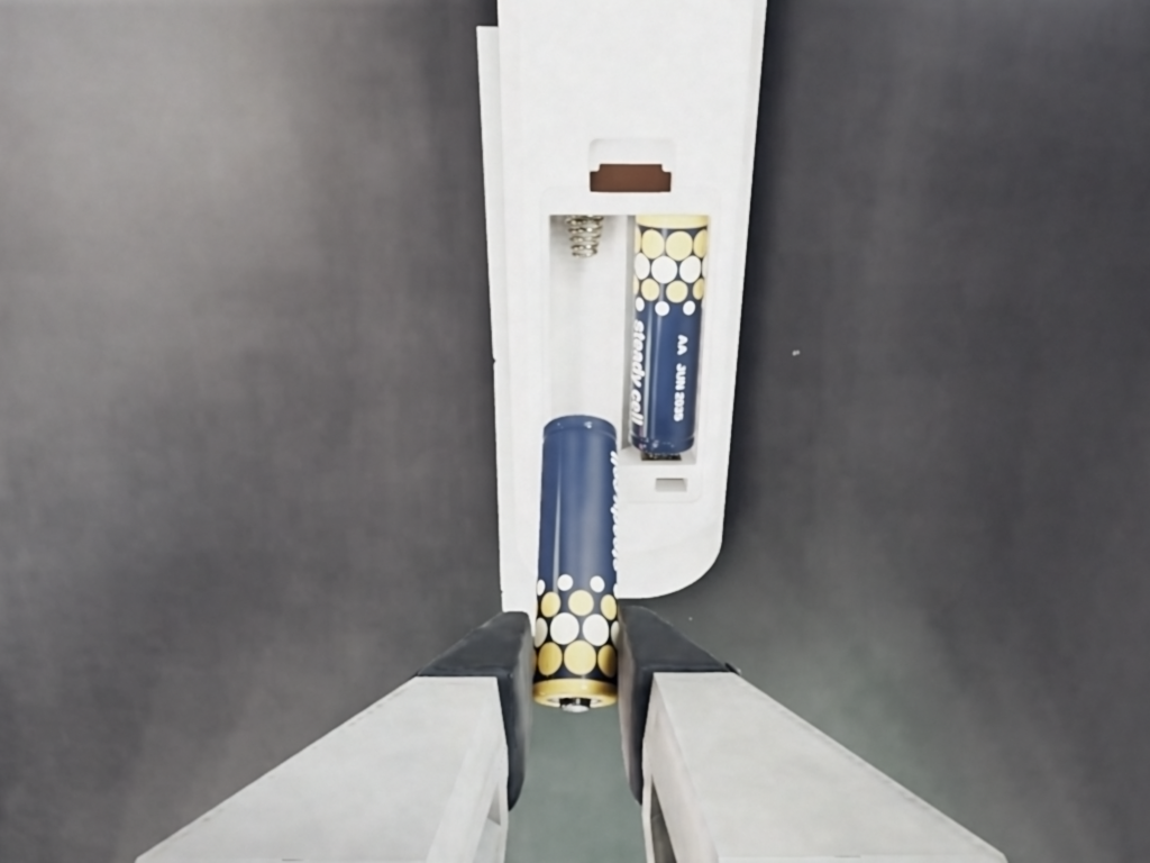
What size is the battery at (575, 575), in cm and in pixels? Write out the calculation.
True span ≈ 5.1 cm
Edges: (575, 413), (575, 709)
Span in the image = 709 − 413 = 296 px
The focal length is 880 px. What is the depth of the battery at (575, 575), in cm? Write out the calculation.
Depth = focal length × true span / span in the image = 880 × 5.1 / 296 = 15.2 cm
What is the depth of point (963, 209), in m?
0.18
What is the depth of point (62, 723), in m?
0.23
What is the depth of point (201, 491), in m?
0.21
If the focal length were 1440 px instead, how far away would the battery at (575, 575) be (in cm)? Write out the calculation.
Depth = focal length × true span / span in the image = 1440 × 5.1 / 296 = 24.8 cm
